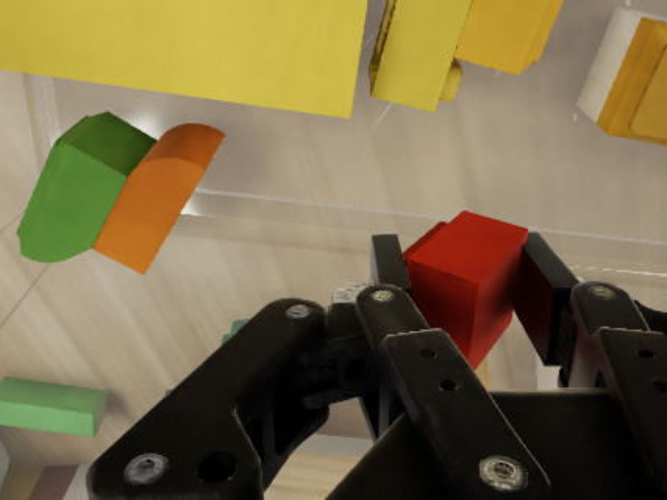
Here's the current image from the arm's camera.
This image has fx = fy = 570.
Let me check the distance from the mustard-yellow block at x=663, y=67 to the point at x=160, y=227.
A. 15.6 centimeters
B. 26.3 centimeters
A.

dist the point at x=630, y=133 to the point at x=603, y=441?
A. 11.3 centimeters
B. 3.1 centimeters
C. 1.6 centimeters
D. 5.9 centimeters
A.

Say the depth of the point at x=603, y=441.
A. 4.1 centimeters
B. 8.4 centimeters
B.

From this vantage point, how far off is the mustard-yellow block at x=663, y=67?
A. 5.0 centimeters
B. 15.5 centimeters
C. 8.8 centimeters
B.

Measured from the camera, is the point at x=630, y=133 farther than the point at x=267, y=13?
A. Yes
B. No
A.

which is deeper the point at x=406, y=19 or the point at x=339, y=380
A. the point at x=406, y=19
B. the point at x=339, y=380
A.

